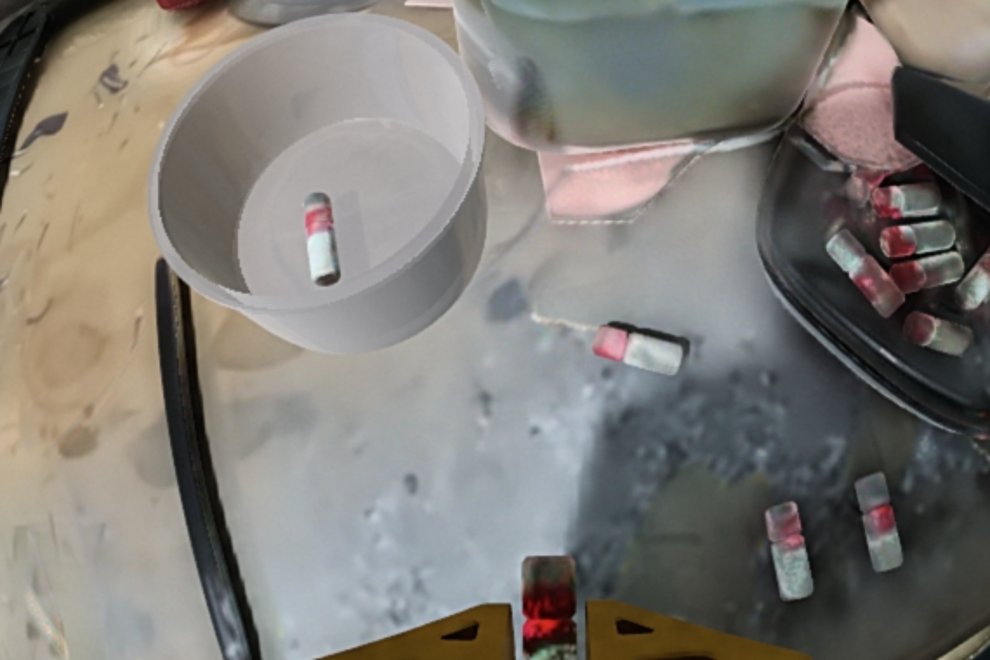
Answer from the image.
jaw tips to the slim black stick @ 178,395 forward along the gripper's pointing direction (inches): 2.8
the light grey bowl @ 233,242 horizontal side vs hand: left
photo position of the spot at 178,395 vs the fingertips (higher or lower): higher
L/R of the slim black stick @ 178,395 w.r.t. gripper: left
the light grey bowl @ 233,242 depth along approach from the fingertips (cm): 10.3
